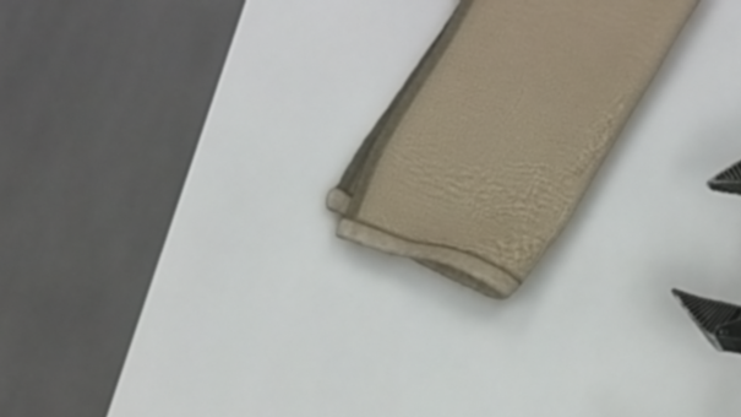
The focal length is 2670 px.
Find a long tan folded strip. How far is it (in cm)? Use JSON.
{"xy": [467, 173], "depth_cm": 202.7}
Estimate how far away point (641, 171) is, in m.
2.026
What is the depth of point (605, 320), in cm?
199.4
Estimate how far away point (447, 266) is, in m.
2.008
